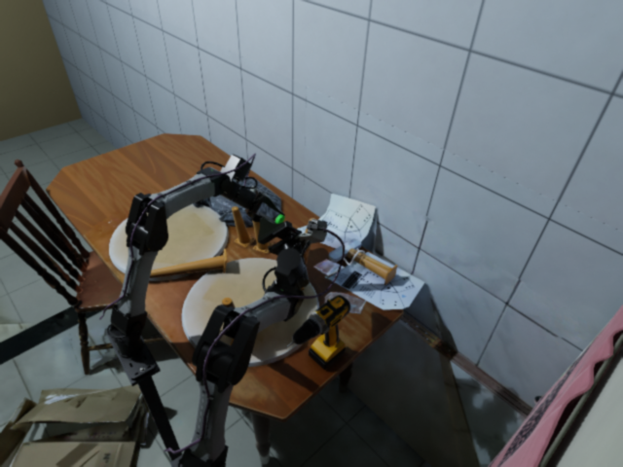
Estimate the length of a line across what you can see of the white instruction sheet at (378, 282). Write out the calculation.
Actual size ≈ 26.0 cm
Opposite edges: (347, 265), (412, 300)
Size in the image = √((412 − 347)² + (300 − 265)²) = 74 px
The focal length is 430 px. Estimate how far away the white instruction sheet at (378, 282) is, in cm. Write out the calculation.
Depth = focal length × actual size ÷ size in the image = 430 × 26.0 ÷ 74 = 151.1 cm
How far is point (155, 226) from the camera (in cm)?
106.8
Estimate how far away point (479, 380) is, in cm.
146.2
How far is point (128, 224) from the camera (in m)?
1.10
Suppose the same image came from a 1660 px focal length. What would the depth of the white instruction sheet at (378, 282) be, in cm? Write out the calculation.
Depth = focal length × actual size ÷ size in the image = 1660 × 26.0 ÷ 74 = 583.2 cm
